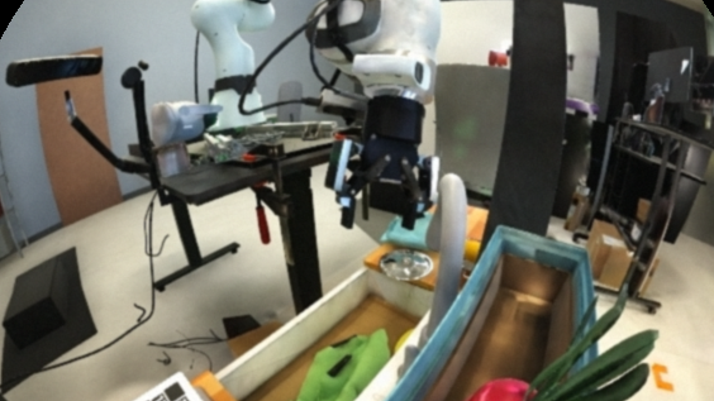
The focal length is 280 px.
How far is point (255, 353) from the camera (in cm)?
33.3
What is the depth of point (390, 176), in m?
0.339
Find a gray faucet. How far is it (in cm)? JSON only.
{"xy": [451, 211], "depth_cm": 20.5}
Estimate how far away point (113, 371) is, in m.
0.752
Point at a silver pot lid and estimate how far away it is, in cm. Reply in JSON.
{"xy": [404, 270], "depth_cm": 48.2}
